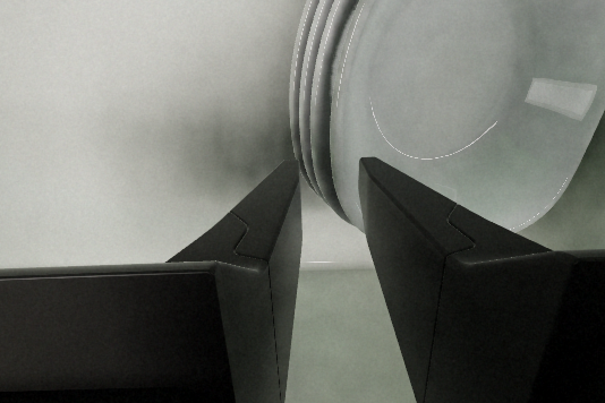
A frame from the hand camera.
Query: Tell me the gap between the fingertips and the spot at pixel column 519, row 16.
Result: 4.6 in.
